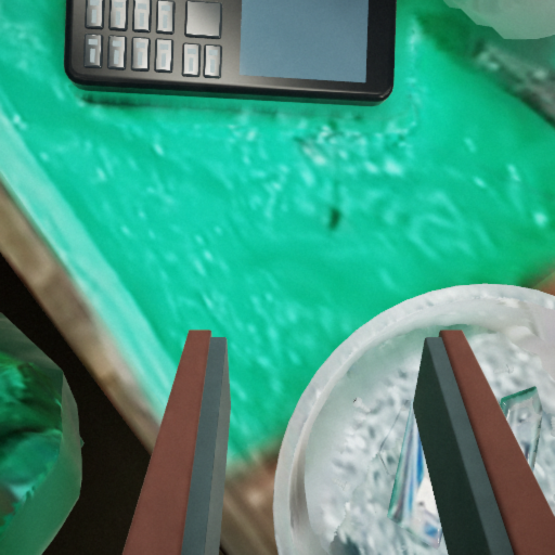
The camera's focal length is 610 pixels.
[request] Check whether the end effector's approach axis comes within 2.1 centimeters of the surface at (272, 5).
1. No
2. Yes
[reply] 1
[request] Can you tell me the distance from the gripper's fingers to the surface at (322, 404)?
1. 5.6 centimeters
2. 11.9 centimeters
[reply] 2
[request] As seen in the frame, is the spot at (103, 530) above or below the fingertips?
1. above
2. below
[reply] 2
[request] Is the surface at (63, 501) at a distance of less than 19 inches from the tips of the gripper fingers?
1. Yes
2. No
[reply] 1
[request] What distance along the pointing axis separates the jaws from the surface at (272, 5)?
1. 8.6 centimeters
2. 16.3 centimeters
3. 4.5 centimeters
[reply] 2
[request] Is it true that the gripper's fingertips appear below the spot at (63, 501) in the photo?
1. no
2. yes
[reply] 1
